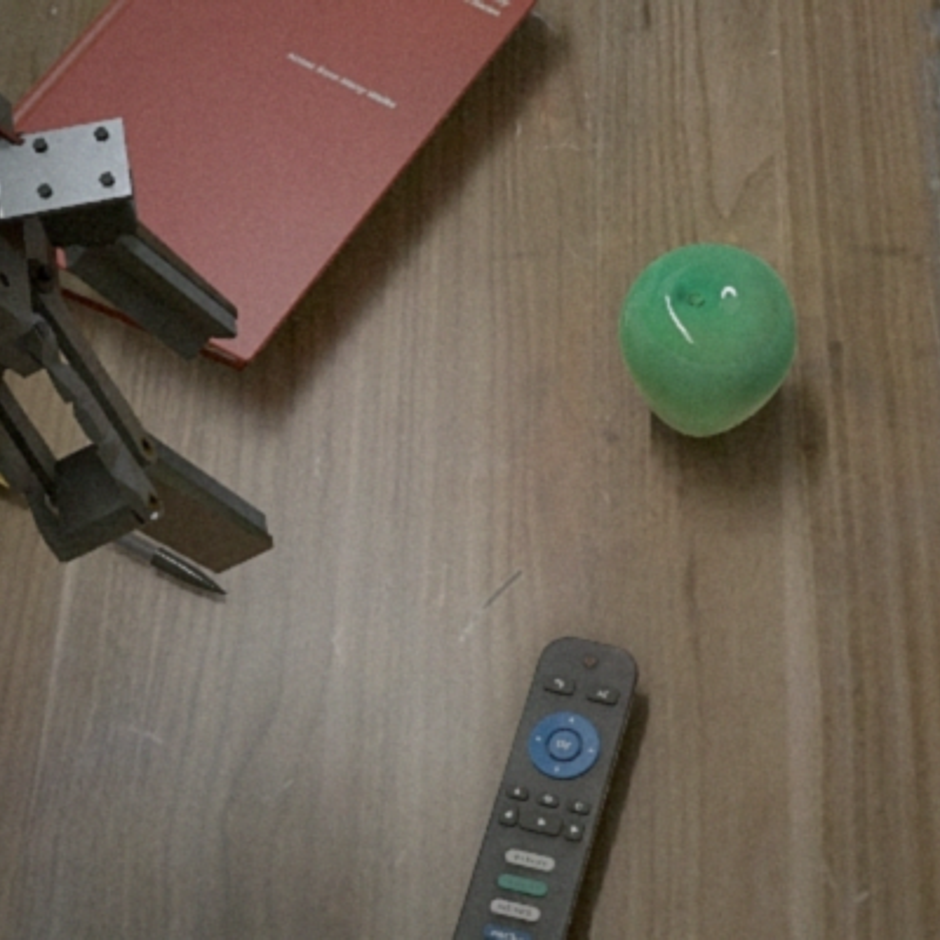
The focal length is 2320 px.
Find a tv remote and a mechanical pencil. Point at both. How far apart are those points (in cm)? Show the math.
Tv remote: pixel (520, 896), depth ≈ 82.8 cm
Mechanical pencil: pixel (142, 551), depth ≈ 90.6 cm
Gap in the image plane ≈ 19.6 cm
Depth gap = 90.6 - 82.8 = 7.8 cm
Total distance = sqrt(gap in the image plane^2 + depth gap^2) = sqrt(19.6^2 + 7.8^2) = 21.1 cm
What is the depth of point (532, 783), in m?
0.849
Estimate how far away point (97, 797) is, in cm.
86.2
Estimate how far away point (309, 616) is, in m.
0.901
